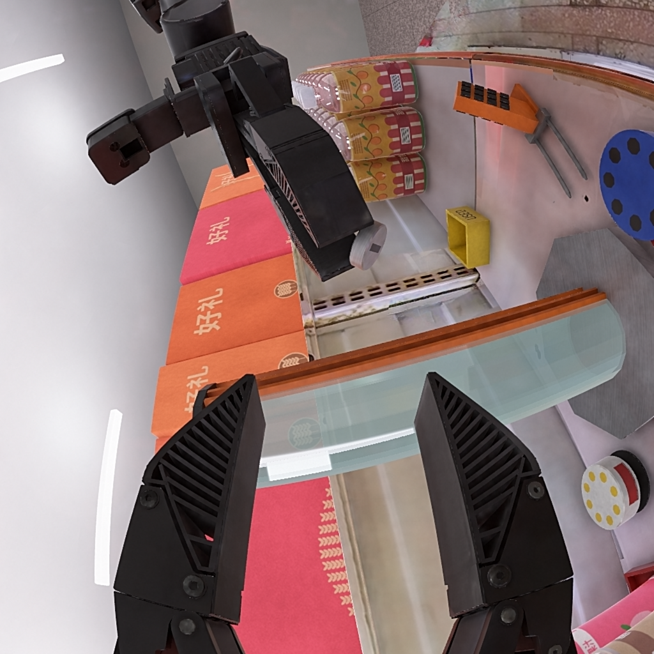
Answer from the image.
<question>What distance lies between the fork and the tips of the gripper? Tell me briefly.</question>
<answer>249 mm in a straight line.</answer>
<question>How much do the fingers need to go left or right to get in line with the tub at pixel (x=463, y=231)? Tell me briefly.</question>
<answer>From here, 181 mm to the right.</answer>
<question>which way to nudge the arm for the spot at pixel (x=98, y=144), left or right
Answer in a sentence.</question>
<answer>That's left.</answer>
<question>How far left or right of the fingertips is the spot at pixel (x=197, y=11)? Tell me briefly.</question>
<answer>For the spot at pixel (x=197, y=11): 136 mm to the left.</answer>
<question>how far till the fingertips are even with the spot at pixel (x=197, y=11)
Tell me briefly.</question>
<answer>282 mm more.</answer>
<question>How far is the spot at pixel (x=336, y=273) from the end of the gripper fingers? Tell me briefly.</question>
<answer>63 mm in a straight line.</answer>
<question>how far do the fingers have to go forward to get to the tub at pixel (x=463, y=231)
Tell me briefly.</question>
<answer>Roughly 332 mm ahead of the tips.</answer>
